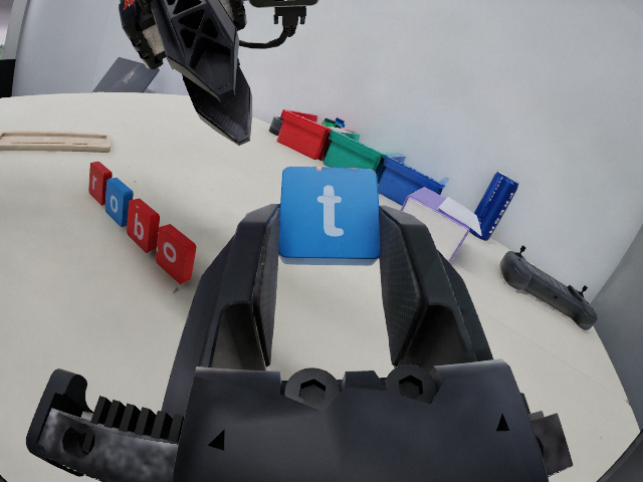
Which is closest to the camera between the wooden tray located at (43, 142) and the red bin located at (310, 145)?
wooden tray
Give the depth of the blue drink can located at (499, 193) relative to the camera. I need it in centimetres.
56.7
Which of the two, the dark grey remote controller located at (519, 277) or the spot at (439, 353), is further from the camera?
dark grey remote controller located at (519, 277)
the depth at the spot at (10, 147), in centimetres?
24.6
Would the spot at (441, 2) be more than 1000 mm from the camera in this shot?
no
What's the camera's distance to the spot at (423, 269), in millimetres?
64
